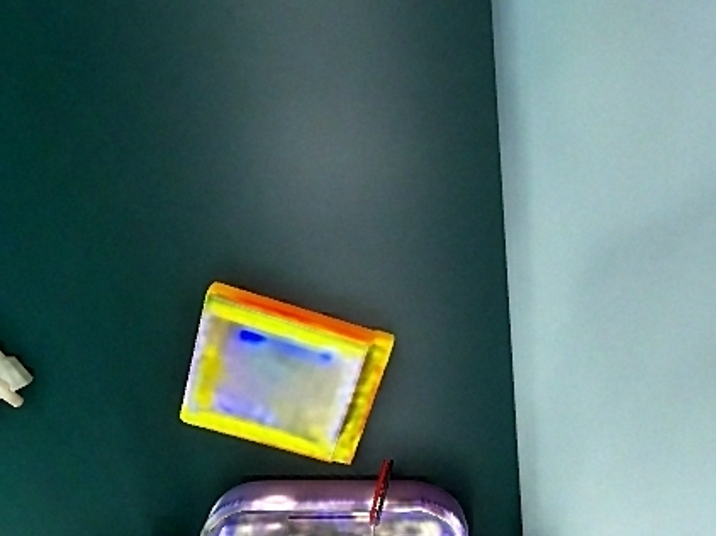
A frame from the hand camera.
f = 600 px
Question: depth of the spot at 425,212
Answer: Approx. 96 millimeters.

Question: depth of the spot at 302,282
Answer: Approx. 102 millimeters.

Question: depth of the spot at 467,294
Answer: Approx. 100 millimeters.

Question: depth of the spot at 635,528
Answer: Approx. 111 millimeters.

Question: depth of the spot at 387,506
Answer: Approx. 103 millimeters.

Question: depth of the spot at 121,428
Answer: Approx. 116 millimeters.

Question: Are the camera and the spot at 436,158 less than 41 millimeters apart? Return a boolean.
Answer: False

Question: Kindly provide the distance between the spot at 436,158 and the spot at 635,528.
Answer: Approx. 83 millimeters.

